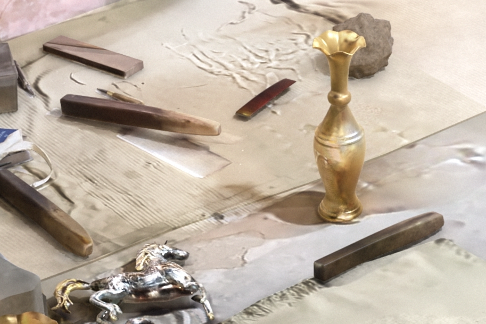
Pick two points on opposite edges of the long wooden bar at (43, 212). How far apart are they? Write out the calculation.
Physical size ≈ 4.1 cm
Opposite edges: (35, 222), (52, 202)
Size in pixels = √((52 - 35)² + (222 - 202)²) = 26 px
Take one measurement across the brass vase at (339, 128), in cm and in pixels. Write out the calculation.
Physical size ≈ 29.9 cm
Opposite edges: (339, 31), (339, 221)
Size in pixels = 221 - 31 = 190 px
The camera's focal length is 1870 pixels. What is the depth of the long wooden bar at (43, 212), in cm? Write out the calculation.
Depth = focal length · physical size / size in pixels = 1870 · 4.1 / 26 = 294.9 cm
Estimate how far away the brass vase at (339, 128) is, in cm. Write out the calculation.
Depth = focal length · physical size / size in pixels = 1870 · 29.9 / 190 = 294.3 cm
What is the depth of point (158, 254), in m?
2.796
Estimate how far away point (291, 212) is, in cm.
293.5
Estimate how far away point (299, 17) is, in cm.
352.4
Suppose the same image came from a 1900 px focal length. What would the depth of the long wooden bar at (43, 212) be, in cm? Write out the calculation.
Depth = focal length · physical size / size in pixels = 1900 · 4.1 / 26 = 299.6 cm
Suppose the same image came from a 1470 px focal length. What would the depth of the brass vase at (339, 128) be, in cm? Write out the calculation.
Depth = focal length · physical size / size in pixels = 1470 · 29.9 / 190 = 231.3 cm
